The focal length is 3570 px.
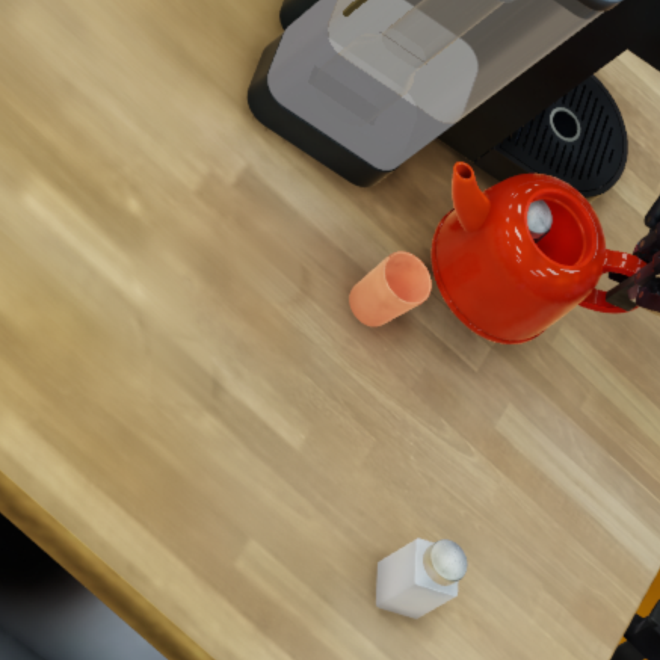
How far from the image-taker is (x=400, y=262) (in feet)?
8.276

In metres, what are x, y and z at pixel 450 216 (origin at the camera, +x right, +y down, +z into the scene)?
(0.086, -0.081, 2.544)

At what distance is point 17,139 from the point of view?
2.433 metres

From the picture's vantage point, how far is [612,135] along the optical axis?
8.862 ft

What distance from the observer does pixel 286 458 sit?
2.454 m

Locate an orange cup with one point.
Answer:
[385, 292]

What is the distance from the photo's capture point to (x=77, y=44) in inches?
98.17

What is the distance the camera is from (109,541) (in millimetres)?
2349

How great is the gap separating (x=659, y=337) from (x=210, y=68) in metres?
0.409

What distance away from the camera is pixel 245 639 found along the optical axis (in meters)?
2.377

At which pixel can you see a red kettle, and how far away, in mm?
(500,255), 2483 mm

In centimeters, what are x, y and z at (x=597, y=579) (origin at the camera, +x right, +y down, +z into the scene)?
(19.2, 17.9, 256.4)

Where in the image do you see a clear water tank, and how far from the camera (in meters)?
[416,0], 2.402 meters

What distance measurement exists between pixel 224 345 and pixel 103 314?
0.311ft

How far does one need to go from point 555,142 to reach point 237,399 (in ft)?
1.205

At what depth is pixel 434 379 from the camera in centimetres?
255.3

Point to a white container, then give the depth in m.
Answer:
[405, 577], 2.420 m
